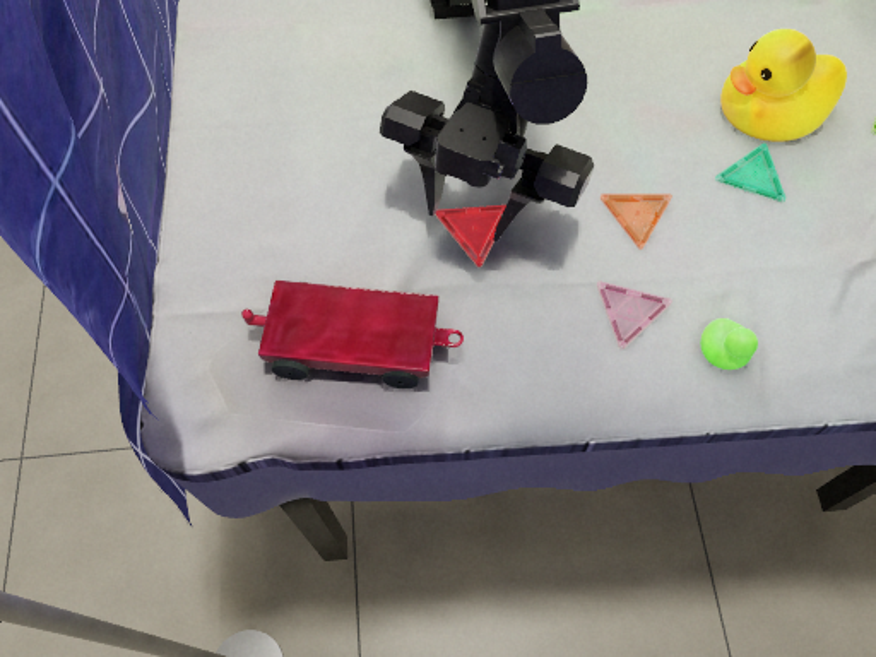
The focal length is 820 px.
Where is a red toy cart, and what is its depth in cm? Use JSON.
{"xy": [337, 315], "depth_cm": 73.1}
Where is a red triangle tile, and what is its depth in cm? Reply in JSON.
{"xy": [474, 242], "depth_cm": 76.6}
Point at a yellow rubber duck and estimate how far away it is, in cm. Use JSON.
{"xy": [775, 105], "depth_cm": 82.4}
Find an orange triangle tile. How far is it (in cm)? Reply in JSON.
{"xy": [649, 211], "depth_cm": 81.5}
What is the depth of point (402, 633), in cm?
134.8
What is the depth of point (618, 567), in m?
1.388
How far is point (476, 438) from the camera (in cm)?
72.1
